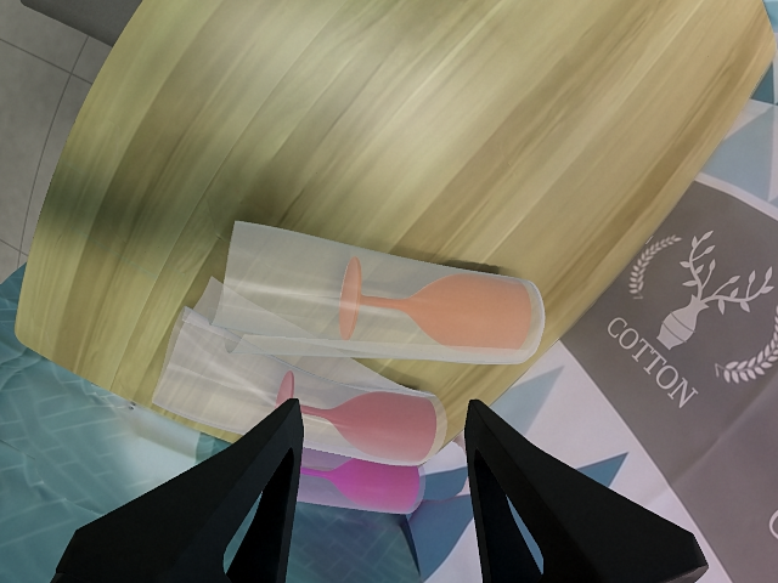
How far left/right, up/down and in/out from the fingertips is the spot at pixel (257, 139) (centimeters)? Format: JSON Positive means right and down and forward. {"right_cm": -10.6, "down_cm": -6.6, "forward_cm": 24.0}
What lateral offset separates the spot at pixel (367, 360) from the gripper's fingertips (centimeters)? Format: JSON Count right as positive. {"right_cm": -2.1}
how do i move the hand so it points straight at the spot at pixel (378, 167), left/right and up/down
Give it in centimeters. Format: JSON Use signs: + is right and down. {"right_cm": -0.6, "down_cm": -3.4}
From where this photo was taken, how far away is the spot at pixel (367, 360) (centimeters)? Format: JSON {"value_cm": 44.6}
how far is the spot at pixel (378, 167) in front of gripper along the direction its pointing
Give it in centimeters. Format: JSON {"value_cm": 26.5}
